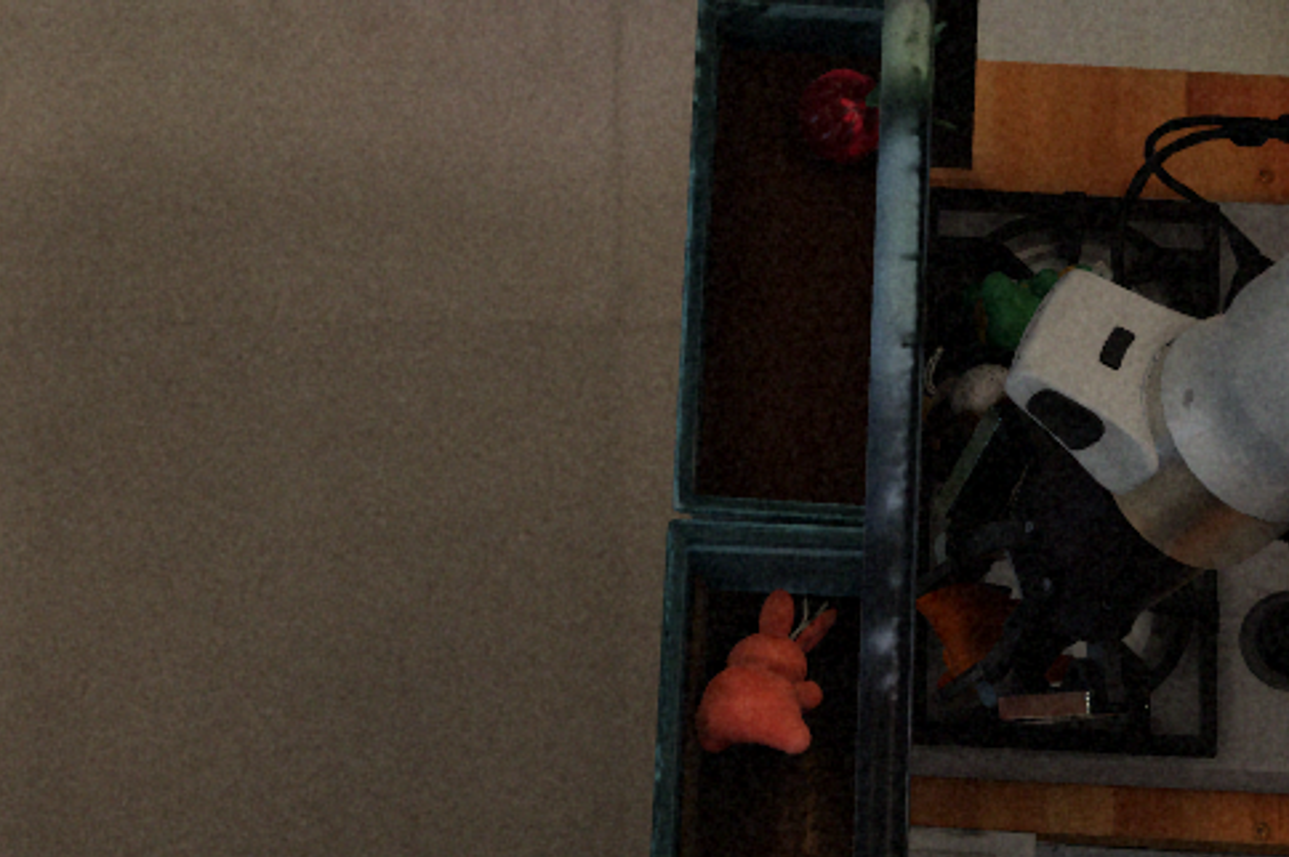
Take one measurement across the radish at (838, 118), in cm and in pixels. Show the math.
Real size ≈ 4.1 cm
Endpoints: (836, 162), (841, 69)
Apparent size = √((841 − 836)² + (162 − 69)²) = 93 px
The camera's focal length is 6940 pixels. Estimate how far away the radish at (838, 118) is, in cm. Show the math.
Depth = focal length × real size ÷ apparent size = 6940 × 4.1 ÷ 93 = 306.0 cm
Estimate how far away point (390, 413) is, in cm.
382.4
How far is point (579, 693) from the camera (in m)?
3.755
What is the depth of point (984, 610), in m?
2.874
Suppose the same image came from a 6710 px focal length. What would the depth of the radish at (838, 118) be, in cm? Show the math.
Depth = focal length × real size ÷ apparent size = 6710 × 4.1 ÷ 93 = 295.8 cm
